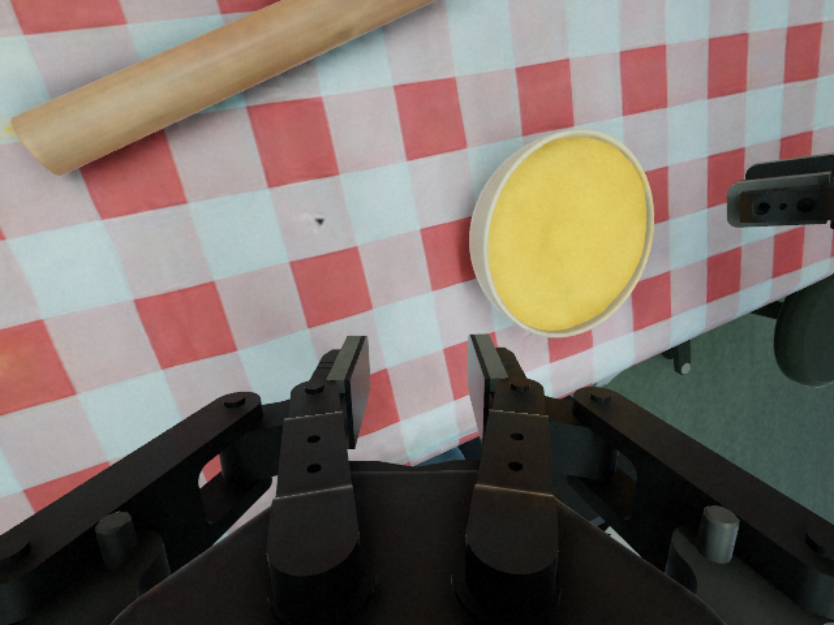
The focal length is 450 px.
Question: how far from the brown wooden rolling pin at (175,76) are the gripper tips right now
Answer: 16 cm

Question: How far is the point at (667,167) laterally from where the fingertips are?
Answer: right 18 cm

Question: Is the point at (306,341) positioned less than 6 cm from the arm's fingertips?
Answer: nope

